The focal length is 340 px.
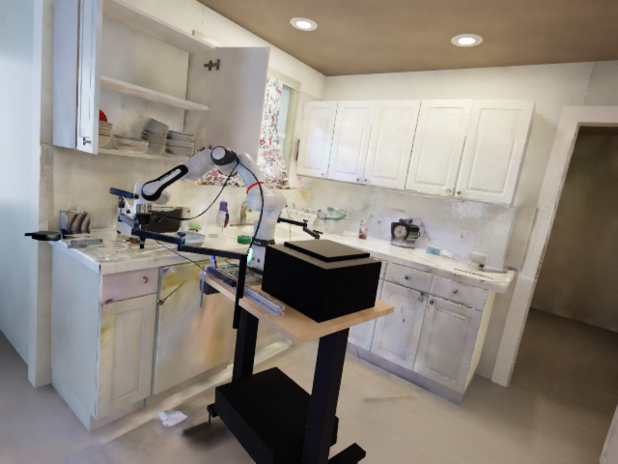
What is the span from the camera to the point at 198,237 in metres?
1.99

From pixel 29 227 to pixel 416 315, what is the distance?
254.1cm

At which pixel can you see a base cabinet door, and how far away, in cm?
(131, 341), 170.4 cm

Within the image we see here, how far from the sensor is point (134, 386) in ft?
5.82

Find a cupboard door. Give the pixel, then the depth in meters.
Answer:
[392, 168], 2.829 meters

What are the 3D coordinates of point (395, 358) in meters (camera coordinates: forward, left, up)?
(2.573, -0.658, -0.960)

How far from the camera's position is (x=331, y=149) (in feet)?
10.36

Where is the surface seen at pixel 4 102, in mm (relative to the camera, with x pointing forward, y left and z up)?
(2114, 1907, 807)

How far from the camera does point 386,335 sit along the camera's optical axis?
2605 millimetres

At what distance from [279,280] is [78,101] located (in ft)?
4.08

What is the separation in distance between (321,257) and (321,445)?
0.81 meters

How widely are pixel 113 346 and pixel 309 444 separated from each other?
1.03m

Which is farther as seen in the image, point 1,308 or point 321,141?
point 321,141

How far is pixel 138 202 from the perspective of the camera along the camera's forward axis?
1.76 m

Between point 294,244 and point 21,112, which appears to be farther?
point 21,112

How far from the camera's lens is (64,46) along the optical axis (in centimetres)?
161.1

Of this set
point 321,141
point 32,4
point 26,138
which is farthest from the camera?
point 321,141

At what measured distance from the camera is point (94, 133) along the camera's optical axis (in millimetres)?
1330

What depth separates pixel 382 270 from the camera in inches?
102.24
